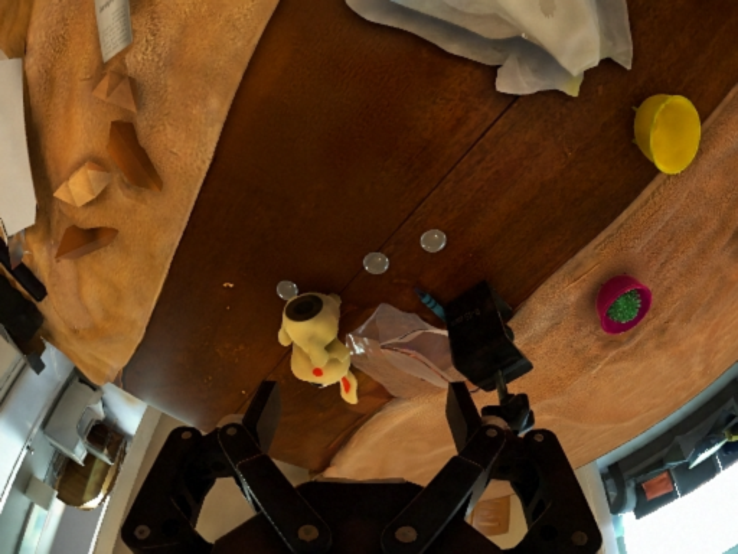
distance camera to the light wooden zigzag block @ [82, 178] = 19.2 centimetres
distance camera to the black clamp @ [495, 368] = 23.2 centimetres
distance camera to the white packet @ [110, 42] = 13.6 centimetres
distance camera to the yellow toy @ [319, 328] = 24.6 centimetres
distance camera to the yellow container @ [666, 142] = 16.7 centimetres
distance camera to the spot at pixel [137, 56] = 14.3 centimetres
